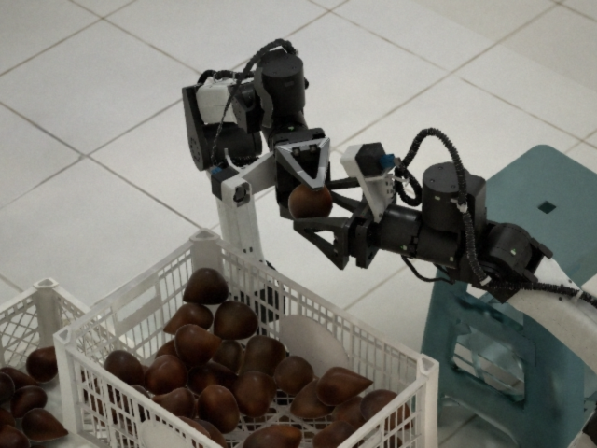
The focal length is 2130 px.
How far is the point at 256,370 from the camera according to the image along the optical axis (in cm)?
269.6

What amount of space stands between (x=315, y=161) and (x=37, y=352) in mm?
717

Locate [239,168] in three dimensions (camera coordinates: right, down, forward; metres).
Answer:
(-0.074, -0.069, 2.664)

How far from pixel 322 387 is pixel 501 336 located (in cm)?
38.1

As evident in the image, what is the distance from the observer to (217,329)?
2.713 metres

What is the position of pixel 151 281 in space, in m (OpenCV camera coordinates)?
(-0.185, 0.072, 2.680)

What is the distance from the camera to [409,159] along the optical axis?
251.3 cm

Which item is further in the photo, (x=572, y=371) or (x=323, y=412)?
(x=572, y=371)

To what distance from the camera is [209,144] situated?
2994 millimetres

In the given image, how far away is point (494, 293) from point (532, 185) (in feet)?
1.383

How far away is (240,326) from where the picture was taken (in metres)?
2.704

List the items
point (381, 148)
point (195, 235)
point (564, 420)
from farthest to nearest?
point (564, 420)
point (195, 235)
point (381, 148)

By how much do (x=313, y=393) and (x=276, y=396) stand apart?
67mm

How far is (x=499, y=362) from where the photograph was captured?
3028mm

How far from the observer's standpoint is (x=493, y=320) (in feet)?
9.515

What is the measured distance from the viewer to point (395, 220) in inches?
100.57

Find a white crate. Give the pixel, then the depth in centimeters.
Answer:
(301, 327), 267.1 centimeters

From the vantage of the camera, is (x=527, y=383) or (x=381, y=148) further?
(x=527, y=383)
